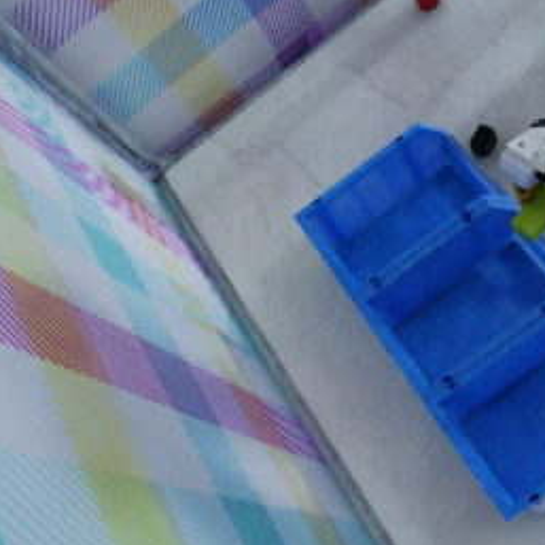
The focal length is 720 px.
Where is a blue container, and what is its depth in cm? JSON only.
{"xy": [510, 289], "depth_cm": 91.9}
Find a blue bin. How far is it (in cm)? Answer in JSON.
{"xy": [537, 444], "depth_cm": 84.2}
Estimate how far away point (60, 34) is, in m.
0.996
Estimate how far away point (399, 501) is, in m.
0.874
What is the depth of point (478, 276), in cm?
93.9
